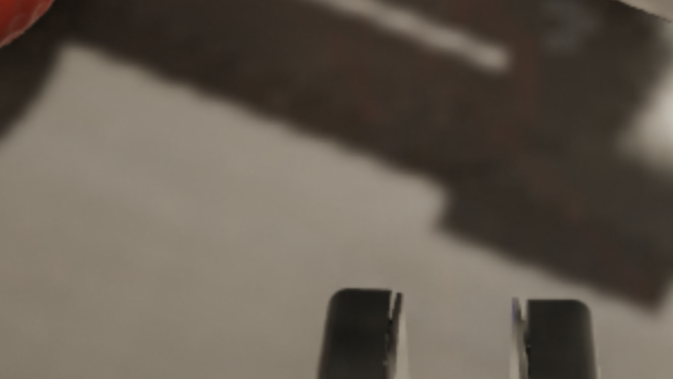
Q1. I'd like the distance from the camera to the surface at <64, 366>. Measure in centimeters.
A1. Approximately 22.0cm.

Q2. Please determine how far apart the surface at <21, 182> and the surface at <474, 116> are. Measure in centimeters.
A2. roughly 5.7cm

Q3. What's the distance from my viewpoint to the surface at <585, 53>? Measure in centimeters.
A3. Approximately 19.9cm.

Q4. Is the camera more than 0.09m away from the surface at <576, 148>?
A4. yes

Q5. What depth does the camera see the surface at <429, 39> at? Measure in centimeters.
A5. 20.0cm, roughly.

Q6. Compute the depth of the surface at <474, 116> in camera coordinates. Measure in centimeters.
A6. The depth is 20.3cm.

